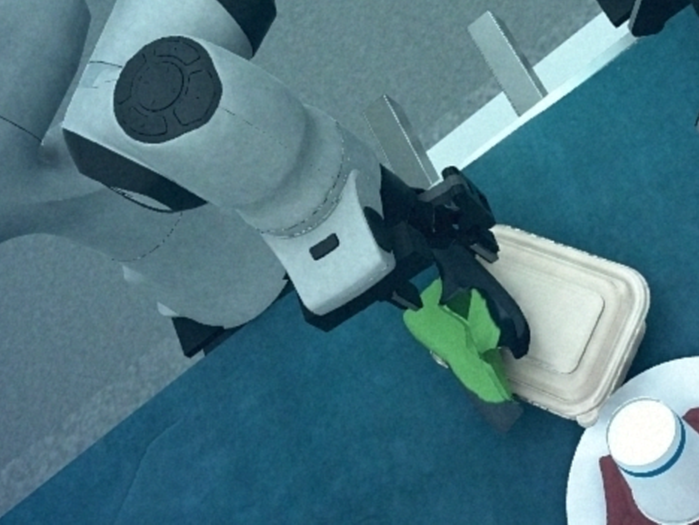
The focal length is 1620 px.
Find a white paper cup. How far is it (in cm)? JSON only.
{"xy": [674, 494], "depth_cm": 111.7}
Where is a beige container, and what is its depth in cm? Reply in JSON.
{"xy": [640, 331], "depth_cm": 125.1}
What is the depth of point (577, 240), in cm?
133.7
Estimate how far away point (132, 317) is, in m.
2.625
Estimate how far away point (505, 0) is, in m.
2.472
